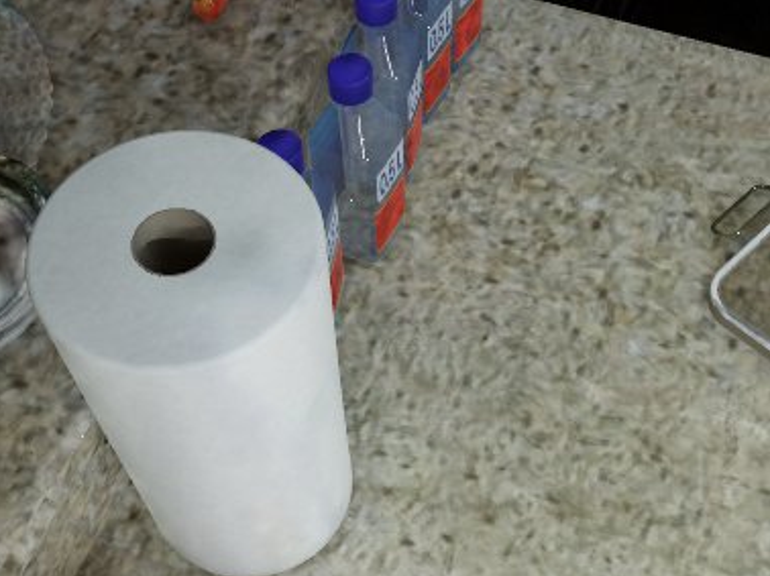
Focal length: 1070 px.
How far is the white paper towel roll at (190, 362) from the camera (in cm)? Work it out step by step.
Real span ≈ 14.2 cm
Edges: (96, 416), (329, 285)
Span in the image = √((329 − 96)² + (416 − 285)²) = 267 px
Distance from the camera = focal length × real span ÷ span in the image = 1070 × 14.2 ÷ 267 = 56.9 cm
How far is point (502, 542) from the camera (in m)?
0.742
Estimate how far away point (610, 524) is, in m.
0.743
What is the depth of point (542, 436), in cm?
77.7
